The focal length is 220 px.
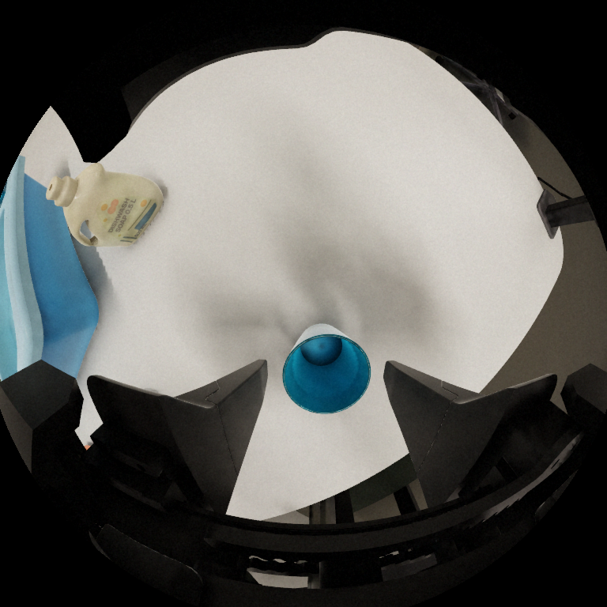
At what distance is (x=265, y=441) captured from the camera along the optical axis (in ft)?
0.523

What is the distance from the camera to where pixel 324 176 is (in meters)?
0.138

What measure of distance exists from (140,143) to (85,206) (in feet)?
0.404

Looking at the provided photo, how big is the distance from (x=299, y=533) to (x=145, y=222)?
0.199 m

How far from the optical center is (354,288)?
0.145m

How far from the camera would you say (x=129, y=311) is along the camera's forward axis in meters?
0.151

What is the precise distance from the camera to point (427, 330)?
0.147 metres

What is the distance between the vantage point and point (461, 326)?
0.480 feet

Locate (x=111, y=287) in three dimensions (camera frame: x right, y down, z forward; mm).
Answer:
(-176, -15, 150)

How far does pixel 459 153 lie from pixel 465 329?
15.6cm

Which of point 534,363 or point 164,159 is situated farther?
point 534,363

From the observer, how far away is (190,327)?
0.151 m

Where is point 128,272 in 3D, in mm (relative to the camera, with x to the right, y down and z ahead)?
(-151, -27, 148)

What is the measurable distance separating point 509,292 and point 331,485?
0.250 m

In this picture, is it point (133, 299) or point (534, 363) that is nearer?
point (133, 299)

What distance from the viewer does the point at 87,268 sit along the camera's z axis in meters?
0.149
